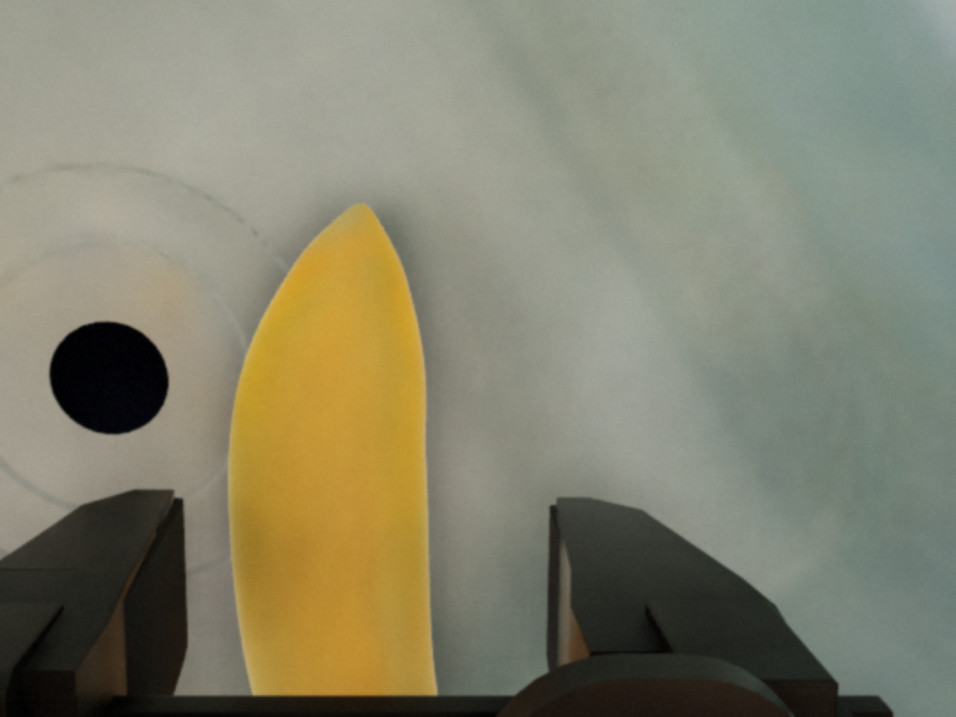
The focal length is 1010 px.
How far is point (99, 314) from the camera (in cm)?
15.3
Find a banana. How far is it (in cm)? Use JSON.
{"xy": [305, 414], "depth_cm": 12.6}
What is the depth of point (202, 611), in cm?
15.8
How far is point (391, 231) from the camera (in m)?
0.150
